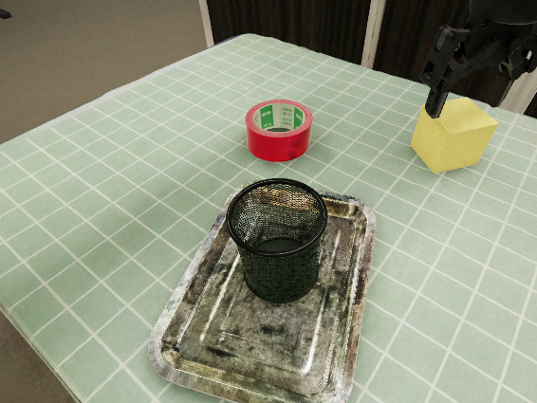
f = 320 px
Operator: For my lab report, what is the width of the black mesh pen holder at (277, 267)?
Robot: 3.0 inches
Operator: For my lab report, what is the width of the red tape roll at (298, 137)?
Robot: 3.8 inches
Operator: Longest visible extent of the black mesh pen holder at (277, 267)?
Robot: 5.0 inches
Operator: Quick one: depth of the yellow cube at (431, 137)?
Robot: 17.6 inches
